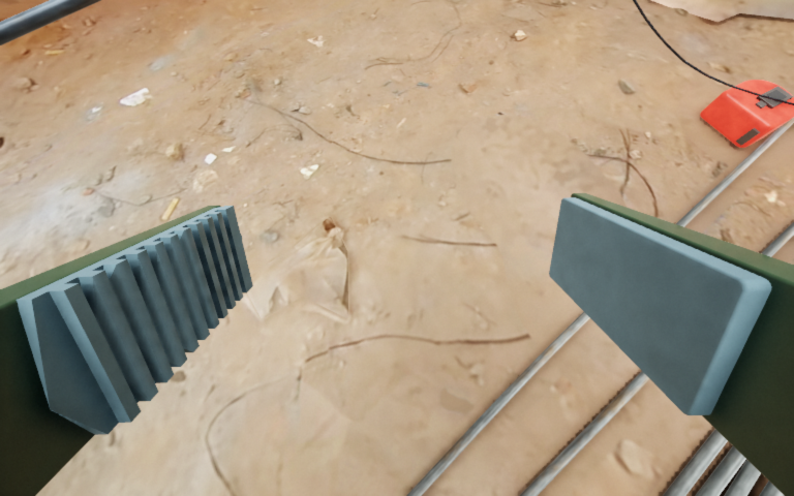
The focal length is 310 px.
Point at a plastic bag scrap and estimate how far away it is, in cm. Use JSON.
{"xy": [315, 271], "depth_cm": 33.0}
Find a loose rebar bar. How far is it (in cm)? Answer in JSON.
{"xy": [522, 381], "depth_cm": 27.5}
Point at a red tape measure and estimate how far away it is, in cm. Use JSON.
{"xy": [736, 116], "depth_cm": 35.9}
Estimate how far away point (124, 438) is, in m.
0.276
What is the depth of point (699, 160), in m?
0.365
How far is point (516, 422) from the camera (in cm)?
27.1
